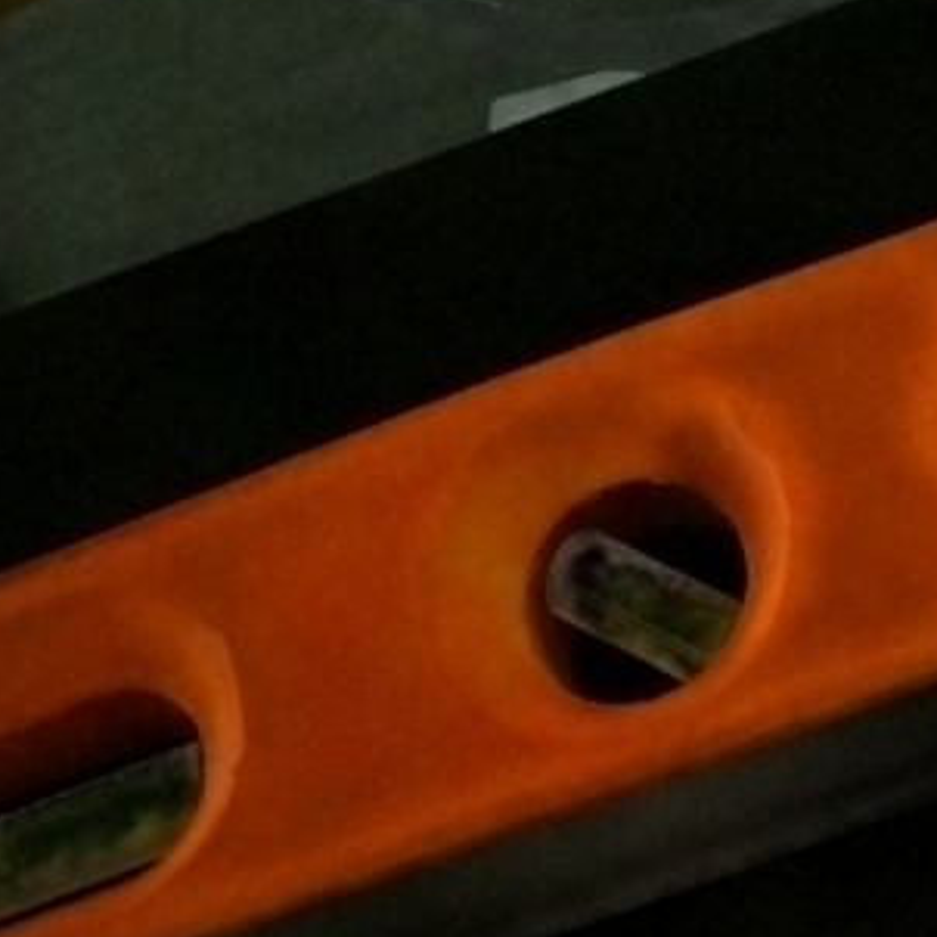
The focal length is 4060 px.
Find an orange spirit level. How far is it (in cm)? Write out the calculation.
Location: (367, 665)
Edges: (440, 400), (624, 912)
Apparent span = √((624 - 440)² + (912 - 400)²) = 544 px
Actual span ≈ 4.3 cm
Distance = focal length × actual span / apparent span = 4060 × 4.3 / 544 = 32.1 cm
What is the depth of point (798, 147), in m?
0.37
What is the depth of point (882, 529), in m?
0.31
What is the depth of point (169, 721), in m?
0.33
